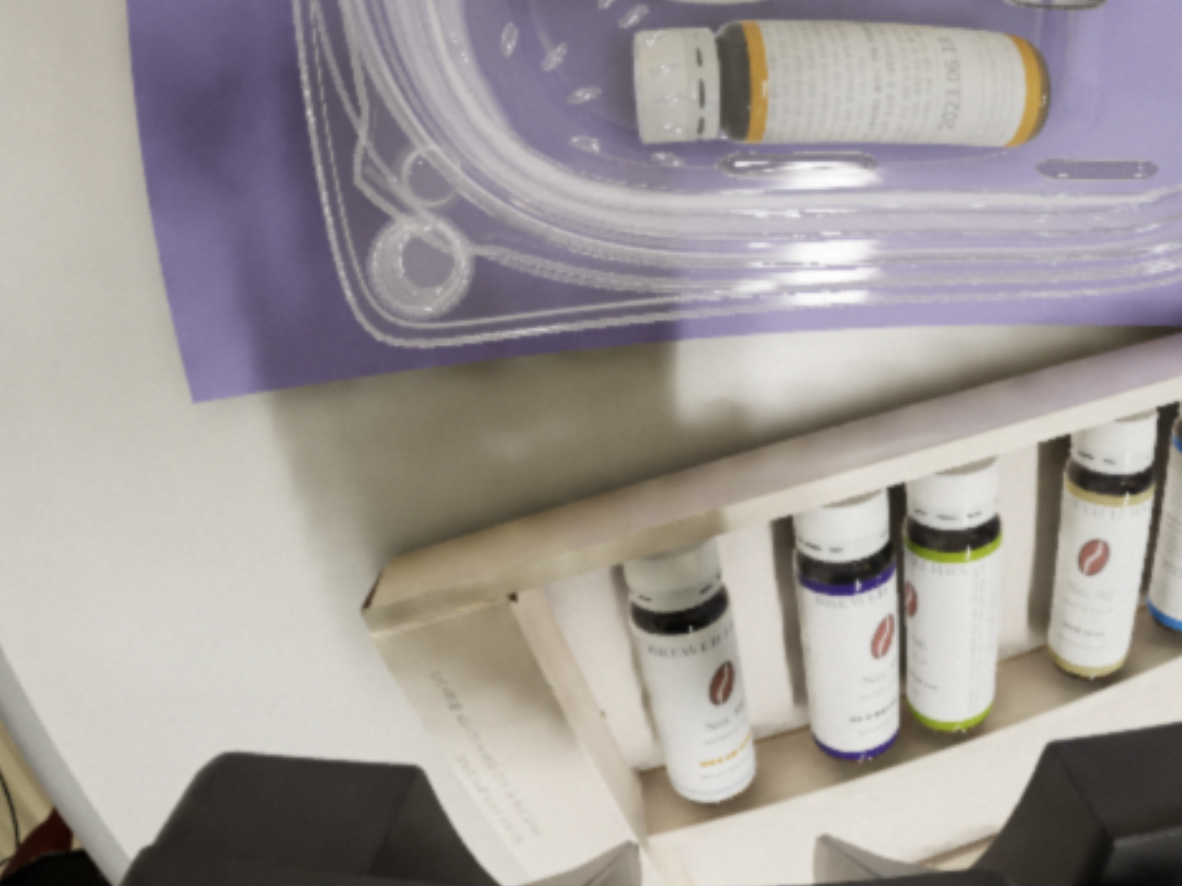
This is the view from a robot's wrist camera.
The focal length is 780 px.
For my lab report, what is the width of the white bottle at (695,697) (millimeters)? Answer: 23
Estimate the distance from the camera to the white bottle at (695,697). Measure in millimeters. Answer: 176
